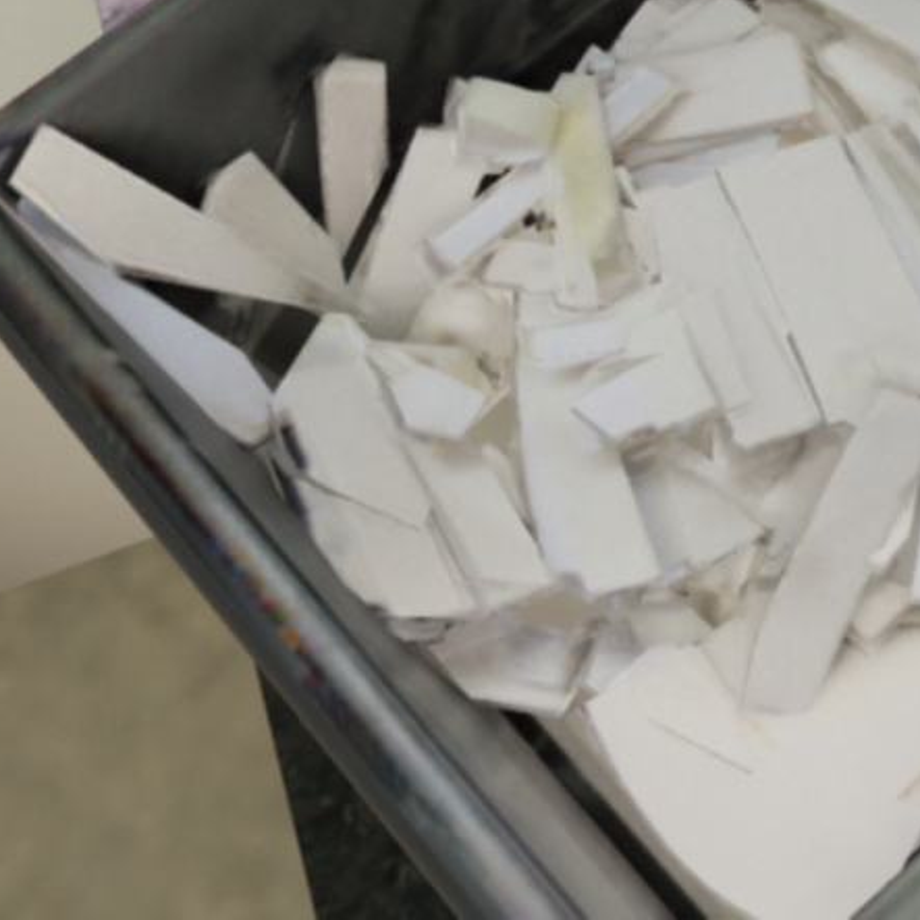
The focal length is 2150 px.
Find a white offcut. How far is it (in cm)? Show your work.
Location: (837, 528)
Opposite edges: (762, 718), (908, 396)
Size in the image = √((908 − 762)² + (718 − 396)²) = 354 px
True size ≈ 10.4 cm
Depth = focal length × true size ÷ size in the image = 2150 × 10.4 ÷ 354 = 63.2 cm
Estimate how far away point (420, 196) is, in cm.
71.1
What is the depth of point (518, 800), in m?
0.558
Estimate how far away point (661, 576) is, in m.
0.629
